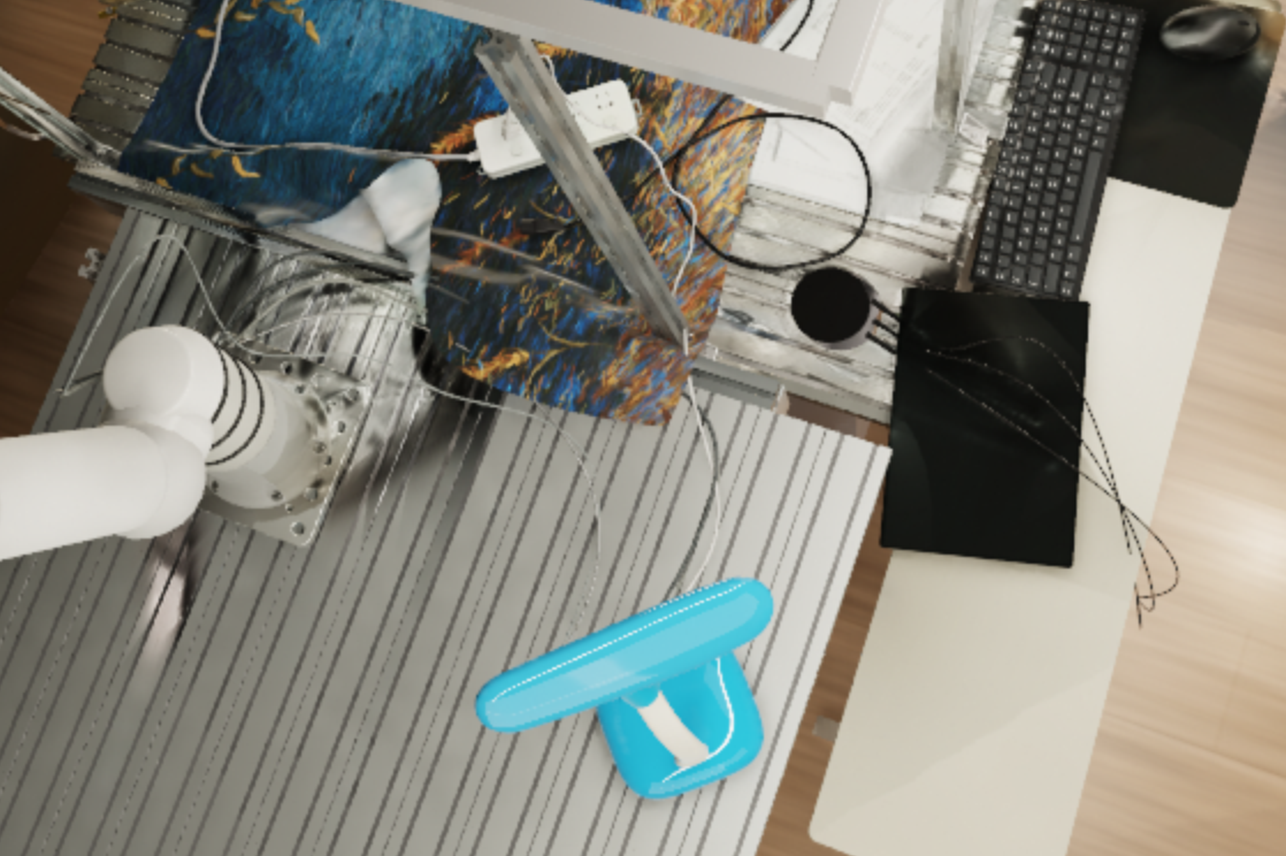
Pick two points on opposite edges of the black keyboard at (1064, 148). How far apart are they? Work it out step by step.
Physical size ~ 12.7 cm
Edge pixels: (1005, 134), (1110, 159)
Size in pixels = sqrt((1110 - 1005)**2 + (159 - 134)**2) = 108 px
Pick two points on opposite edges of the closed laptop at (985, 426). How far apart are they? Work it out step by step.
Physical size ~ 31.6 cm
Edge pixels: (975, 558), (997, 295)
Size in pixels = sqrt((997 - 975)**2 + (558 - 295)**2) = 264 px
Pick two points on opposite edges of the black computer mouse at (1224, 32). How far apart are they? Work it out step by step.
Physical size ~ 11.5 cm
Edge pixels: (1160, 32), (1260, 32)
Size in pixels = 1260 - 1160 = 100 px
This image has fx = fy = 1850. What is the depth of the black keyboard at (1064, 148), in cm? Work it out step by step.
Depth = focal length * physical size / size in pixels = 1850 * 12.7 / 108 = 217.5 cm
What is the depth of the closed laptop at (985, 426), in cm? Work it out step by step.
Depth = focal length * physical size / size in pixels = 1850 * 31.6 / 264 = 221.4 cm
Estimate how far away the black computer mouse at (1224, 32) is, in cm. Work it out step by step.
Depth = focal length * physical size / size in pixels = 1850 * 11.5 / 100 = 212.8 cm
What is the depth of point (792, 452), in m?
2.17
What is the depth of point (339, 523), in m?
2.27
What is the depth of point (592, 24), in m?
1.29
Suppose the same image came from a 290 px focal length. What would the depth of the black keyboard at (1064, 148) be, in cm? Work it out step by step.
Depth = focal length * physical size / size in pixels = 290 * 12.7 / 108 = 34.1 cm
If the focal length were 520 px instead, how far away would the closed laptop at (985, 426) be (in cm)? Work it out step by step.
Depth = focal length * physical size / size in pixels = 520 * 31.6 / 264 = 62.2 cm
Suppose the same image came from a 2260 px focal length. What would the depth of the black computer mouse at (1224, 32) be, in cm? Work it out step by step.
Depth = focal length * physical size / size in pixels = 2260 * 11.5 / 100 = 259.9 cm
